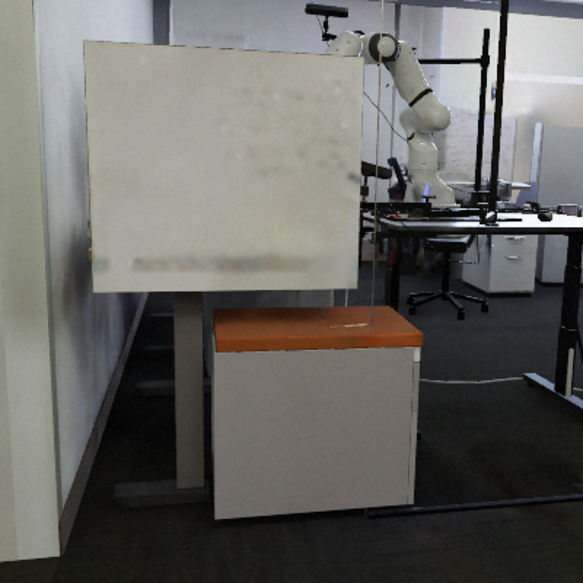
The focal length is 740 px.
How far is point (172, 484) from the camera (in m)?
2.242
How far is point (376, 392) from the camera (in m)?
2.100
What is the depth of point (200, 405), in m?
2.183
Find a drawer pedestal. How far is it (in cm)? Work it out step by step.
Position in the image: (270, 449)
Edge pixels: (211, 413), (416, 413)
Apparent span = 416 - 211 = 205 px
Actual span: about 58.0 cm
Distance = focal length * actual span / apparent span = 740 * 58.0 / 205 = 209.4 cm
